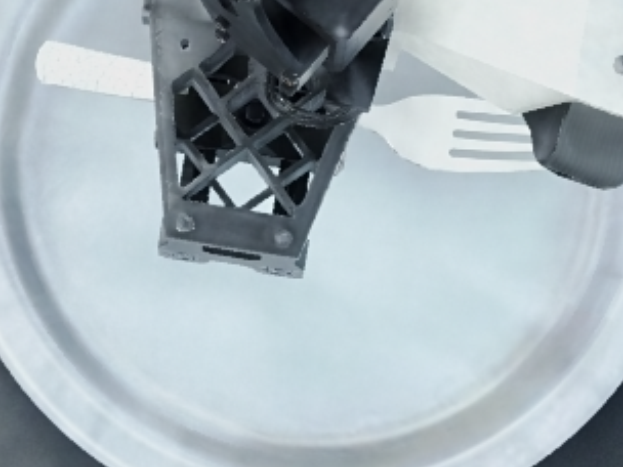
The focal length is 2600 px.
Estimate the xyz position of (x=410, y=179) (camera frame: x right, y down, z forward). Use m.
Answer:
(0.036, -0.019, 0.935)

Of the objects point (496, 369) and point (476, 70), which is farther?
point (496, 369)

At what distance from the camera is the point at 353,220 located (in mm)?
932

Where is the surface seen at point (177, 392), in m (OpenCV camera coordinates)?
(-0.047, 0.056, 0.917)

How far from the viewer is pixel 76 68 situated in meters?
0.89

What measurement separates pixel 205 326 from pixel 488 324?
100 mm

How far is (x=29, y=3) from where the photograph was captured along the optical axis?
929 mm

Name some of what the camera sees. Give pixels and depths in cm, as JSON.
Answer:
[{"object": "white fork", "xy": [410, 117], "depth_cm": 88.8}]

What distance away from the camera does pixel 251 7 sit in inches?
26.74

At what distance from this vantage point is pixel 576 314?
3.021 ft

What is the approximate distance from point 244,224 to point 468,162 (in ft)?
0.45

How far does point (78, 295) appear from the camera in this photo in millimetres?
923

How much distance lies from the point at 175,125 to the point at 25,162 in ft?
0.55

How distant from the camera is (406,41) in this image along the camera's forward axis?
0.75 m

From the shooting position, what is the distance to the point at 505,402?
0.91 meters

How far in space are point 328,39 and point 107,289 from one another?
243 mm
